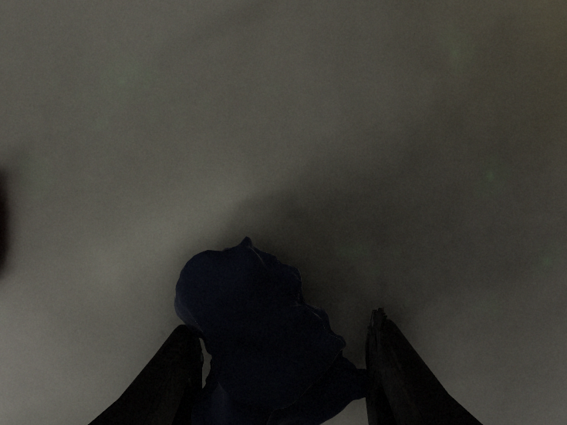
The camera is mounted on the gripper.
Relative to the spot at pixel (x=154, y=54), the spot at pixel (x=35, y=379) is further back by 3.1 centimetres.
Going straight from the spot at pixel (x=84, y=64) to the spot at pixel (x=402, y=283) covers 11.7 centimetres.
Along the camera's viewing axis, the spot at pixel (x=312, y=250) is 10.8 centimetres out.
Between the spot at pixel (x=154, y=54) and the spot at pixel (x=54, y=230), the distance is 6.5 centimetres.
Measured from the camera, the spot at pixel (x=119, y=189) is 10.3 centimetres away.
